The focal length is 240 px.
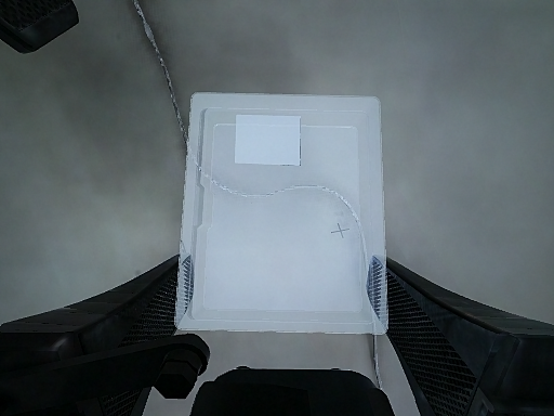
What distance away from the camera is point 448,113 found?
184 mm

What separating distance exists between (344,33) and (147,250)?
0.22 meters

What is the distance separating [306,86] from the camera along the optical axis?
182 mm

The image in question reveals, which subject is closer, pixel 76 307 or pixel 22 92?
pixel 76 307

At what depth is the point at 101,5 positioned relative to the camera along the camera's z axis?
0.598 ft

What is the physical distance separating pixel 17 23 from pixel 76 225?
131 millimetres

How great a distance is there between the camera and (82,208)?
0.16 meters

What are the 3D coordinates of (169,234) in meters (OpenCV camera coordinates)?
(-0.072, 0.018, 0.164)

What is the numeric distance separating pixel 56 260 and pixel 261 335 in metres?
0.14

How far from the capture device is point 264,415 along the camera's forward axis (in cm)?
2.5

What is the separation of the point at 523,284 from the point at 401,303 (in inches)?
5.71

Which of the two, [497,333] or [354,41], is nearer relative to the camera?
[497,333]

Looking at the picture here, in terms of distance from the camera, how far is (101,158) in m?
0.17

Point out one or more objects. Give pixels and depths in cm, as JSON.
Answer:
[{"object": "translucent case", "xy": [318, 186], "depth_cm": 11.1}, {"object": "grey cable", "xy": [170, 87], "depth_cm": 17.4}]

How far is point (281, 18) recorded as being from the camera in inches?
7.38

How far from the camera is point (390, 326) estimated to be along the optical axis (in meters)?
0.10

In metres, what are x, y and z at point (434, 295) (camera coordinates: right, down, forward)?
(0.053, 0.029, 0.082)

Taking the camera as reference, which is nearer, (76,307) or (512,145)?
(76,307)
